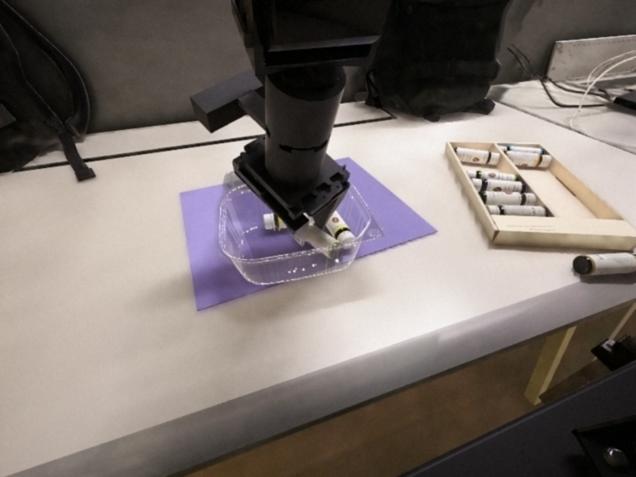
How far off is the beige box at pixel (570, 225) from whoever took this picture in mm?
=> Approximately 383 mm
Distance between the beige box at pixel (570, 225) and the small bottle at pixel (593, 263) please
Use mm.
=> Approximately 67 mm
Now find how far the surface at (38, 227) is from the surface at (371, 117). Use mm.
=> Approximately 717 mm
